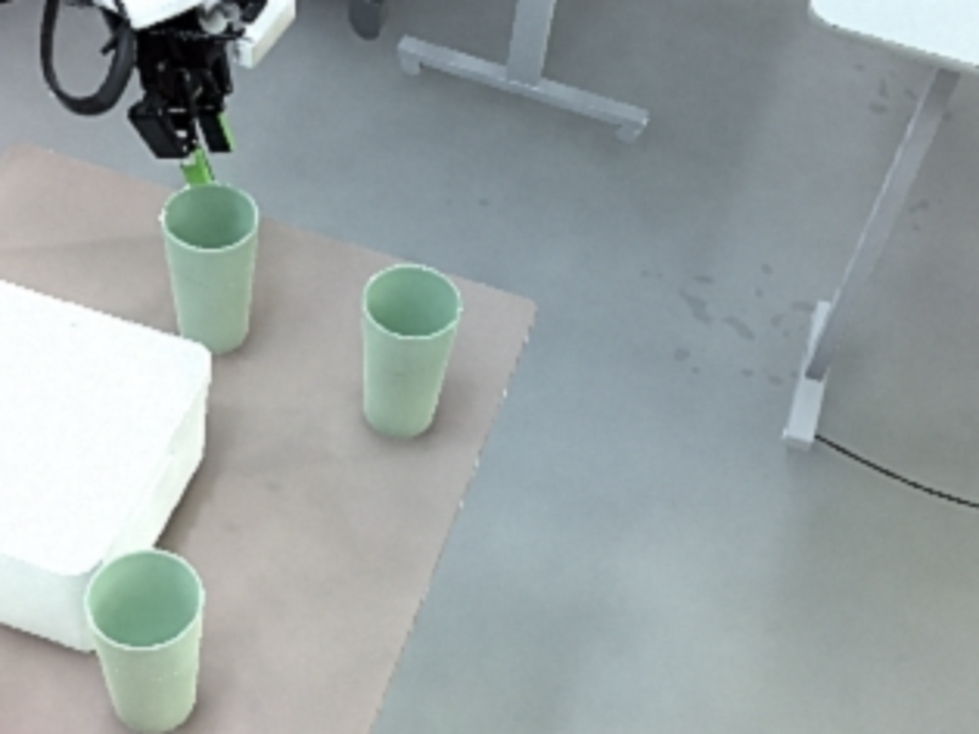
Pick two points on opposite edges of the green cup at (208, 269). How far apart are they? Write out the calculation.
Actual size ≈ 7.5 cm
Edges: (171, 269), (254, 269)
Size in pixels = 254 - 171 = 83 px
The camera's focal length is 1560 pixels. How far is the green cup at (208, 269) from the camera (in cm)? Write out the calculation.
Depth = focal length · actual size / size in pixels = 1560 · 7.5 / 83 = 141.0 cm
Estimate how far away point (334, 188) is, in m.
2.967
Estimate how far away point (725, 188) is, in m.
3.075
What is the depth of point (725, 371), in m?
2.779
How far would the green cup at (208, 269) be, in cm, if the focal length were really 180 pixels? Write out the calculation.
Depth = focal length · actual size / size in pixels = 180 · 7.5 / 83 = 16.3 cm
